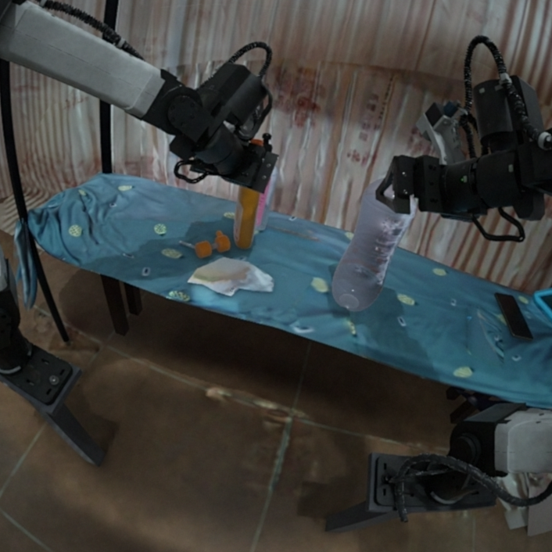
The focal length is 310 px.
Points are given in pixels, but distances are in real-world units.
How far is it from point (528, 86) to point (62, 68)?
438 millimetres

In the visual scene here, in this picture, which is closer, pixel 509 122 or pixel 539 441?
pixel 539 441

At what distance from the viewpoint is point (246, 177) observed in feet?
1.46

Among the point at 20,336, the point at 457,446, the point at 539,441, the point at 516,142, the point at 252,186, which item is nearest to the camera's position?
the point at 539,441

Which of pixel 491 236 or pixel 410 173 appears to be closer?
pixel 491 236

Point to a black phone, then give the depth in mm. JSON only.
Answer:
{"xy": [505, 299], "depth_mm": 676}

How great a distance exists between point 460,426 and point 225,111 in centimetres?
44.9

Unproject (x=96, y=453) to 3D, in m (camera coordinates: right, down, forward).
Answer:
(-0.427, 0.428, 0.577)

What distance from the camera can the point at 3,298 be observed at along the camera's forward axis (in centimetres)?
25.5

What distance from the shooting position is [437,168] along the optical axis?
12.10 inches

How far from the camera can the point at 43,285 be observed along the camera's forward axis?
2.275 ft

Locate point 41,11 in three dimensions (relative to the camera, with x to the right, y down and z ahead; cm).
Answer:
(-19.6, -21.9, 13.7)

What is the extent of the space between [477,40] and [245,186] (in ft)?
1.23

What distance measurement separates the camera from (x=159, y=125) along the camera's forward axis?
0.938 feet

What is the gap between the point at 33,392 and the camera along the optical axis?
0.990 ft

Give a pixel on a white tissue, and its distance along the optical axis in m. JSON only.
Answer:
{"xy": [223, 269], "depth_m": 0.587}

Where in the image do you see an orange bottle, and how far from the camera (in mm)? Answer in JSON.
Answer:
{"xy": [246, 199], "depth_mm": 579}

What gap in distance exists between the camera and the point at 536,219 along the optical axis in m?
0.22

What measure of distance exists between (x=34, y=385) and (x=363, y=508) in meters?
0.58

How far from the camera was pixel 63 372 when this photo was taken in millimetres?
339
